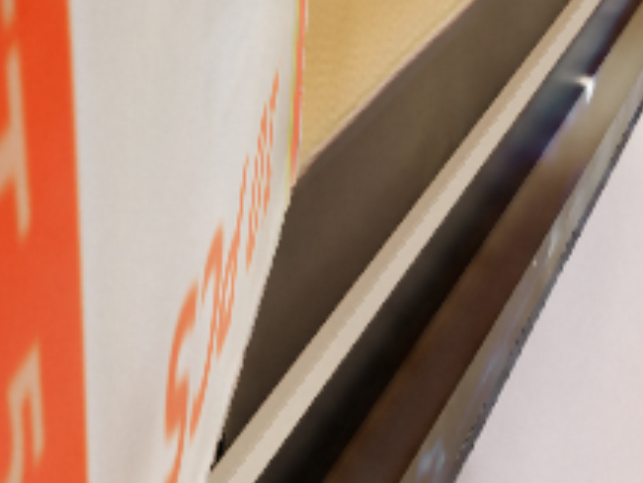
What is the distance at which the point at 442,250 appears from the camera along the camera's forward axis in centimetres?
38.2

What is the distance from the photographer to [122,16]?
116 mm

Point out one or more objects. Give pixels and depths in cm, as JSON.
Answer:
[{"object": "large white board", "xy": [591, 475], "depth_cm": 75.3}]

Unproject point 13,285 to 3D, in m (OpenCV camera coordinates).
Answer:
(-0.016, 0.002, 0.098)

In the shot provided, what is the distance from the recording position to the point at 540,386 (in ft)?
1.913

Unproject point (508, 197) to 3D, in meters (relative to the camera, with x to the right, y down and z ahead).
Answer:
(0.039, -0.009, 0.411)

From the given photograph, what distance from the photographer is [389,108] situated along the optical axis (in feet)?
1.174

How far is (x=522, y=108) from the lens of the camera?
0.467 m

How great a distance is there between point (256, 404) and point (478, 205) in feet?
0.374

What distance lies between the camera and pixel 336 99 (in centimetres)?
30.3

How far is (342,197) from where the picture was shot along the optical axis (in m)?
0.335

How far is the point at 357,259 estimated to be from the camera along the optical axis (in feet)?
1.156
